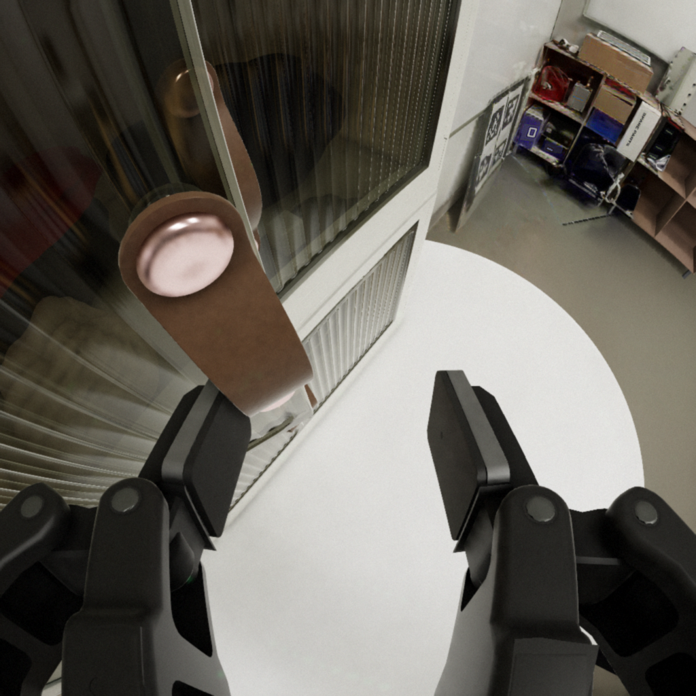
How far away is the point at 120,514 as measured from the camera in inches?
1.61

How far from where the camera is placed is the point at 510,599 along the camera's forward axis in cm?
3.1

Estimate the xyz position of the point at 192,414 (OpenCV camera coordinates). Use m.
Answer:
(-0.032, 0.014, 0.067)

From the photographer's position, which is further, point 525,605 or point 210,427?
point 210,427

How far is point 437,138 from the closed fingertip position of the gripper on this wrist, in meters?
0.239

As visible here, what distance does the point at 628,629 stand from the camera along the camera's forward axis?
0.036 m

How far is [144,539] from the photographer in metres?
0.038

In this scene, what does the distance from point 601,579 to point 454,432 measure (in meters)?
0.041

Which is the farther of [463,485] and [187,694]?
[463,485]

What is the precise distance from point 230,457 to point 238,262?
4.4 centimetres

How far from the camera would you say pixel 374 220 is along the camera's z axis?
0.244 metres

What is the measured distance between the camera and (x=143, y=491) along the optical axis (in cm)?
4.6

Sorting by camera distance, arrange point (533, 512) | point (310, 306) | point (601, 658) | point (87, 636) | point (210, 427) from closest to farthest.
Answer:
point (87, 636) → point (533, 512) → point (210, 427) → point (310, 306) → point (601, 658)

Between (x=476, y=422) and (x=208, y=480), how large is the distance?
0.053 m

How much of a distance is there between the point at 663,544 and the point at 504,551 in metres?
0.027

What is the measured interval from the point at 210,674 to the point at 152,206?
2.68 inches

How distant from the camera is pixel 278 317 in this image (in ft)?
0.216

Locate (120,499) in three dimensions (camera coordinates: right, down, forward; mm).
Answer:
(-35, 23, 43)

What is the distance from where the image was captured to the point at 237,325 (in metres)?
0.062

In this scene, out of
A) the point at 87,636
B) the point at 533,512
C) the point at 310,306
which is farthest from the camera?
the point at 310,306

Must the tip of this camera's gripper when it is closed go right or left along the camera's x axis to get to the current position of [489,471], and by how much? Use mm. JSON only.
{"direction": "right", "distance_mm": 26}

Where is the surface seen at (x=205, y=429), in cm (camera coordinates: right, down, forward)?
(-2.7, 1.6, 6.3)

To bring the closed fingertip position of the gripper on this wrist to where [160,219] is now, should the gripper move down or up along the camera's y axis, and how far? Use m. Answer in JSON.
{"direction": "up", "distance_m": 0.031}

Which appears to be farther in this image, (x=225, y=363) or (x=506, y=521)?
(x=225, y=363)

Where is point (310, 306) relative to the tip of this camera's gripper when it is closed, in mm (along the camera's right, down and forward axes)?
(-23, -42, 156)

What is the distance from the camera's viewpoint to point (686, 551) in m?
0.029

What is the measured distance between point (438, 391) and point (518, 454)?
25 millimetres
